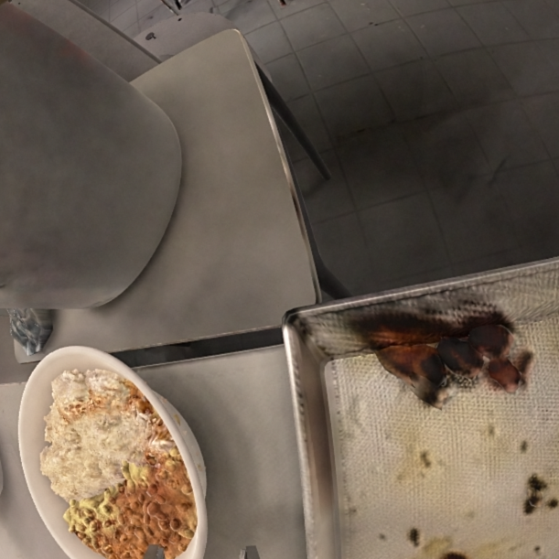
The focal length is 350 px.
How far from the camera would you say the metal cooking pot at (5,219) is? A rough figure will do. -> 8 in.
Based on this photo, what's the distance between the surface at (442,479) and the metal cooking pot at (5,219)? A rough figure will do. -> 13 in.
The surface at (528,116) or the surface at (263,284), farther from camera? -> The surface at (528,116).
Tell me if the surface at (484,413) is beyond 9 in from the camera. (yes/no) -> No.
